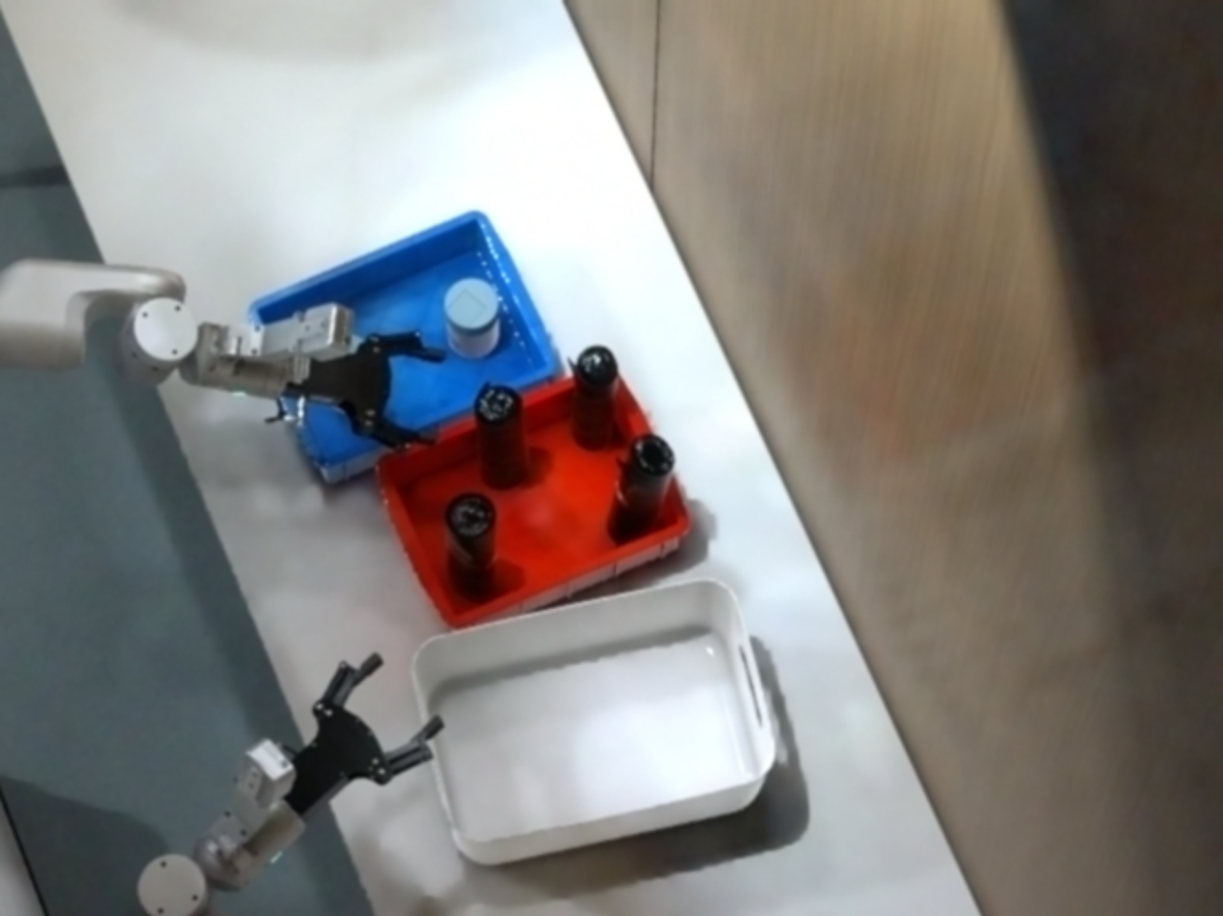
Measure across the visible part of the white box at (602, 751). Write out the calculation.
Actual span ~ 21.1 cm
Endpoints: (570, 605), (621, 835)
Span in the image = sqrt((621 - 570)**2 + (835 - 605)**2) = 236 px
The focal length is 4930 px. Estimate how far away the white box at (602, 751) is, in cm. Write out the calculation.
Distance from the camera = focal length * actual span / span in the image = 4930 * 21.1 / 236 = 440.8 cm
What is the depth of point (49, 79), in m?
4.739
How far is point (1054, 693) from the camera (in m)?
3.792
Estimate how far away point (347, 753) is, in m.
4.231
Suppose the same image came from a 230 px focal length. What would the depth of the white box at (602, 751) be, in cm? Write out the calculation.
Distance from the camera = focal length * actual span / span in the image = 230 * 21.1 / 236 = 20.6 cm
